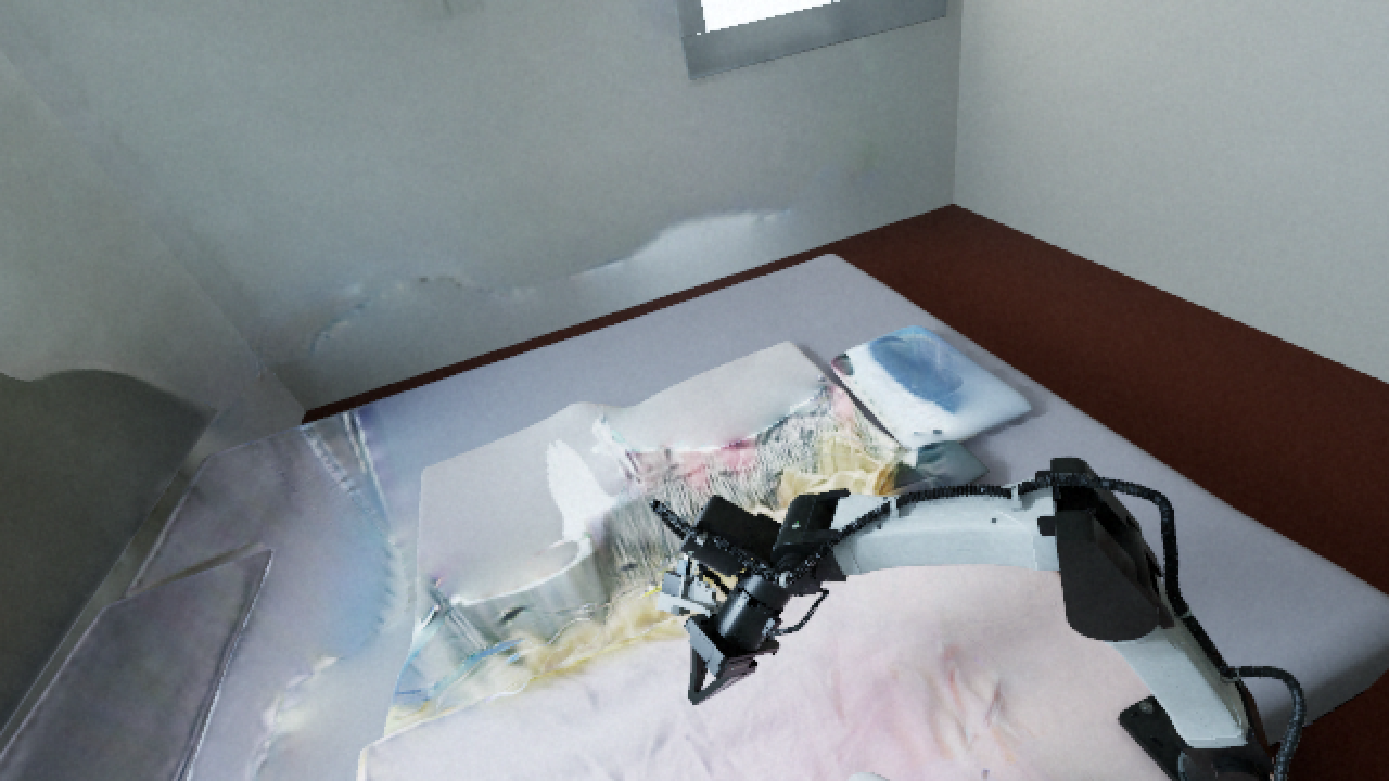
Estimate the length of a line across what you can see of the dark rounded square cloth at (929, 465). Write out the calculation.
Physical span ≈ 16.7 cm
Edge pixels: (892, 469), (980, 461)
Span in the image = sqrt((980 - 892)^2 + (469 - 461)^2) = 88 px
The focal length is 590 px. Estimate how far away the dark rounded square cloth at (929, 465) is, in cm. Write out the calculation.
Distance = focal length * physical span / span in the image = 590 * 16.7 / 88 = 112.0 cm
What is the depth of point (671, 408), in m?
1.446
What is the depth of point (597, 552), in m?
1.107
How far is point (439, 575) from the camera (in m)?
1.151
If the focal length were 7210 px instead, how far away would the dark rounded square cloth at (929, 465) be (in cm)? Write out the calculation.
Distance = focal length * physical span / span in the image = 7210 * 16.7 / 88 = 1368.3 cm
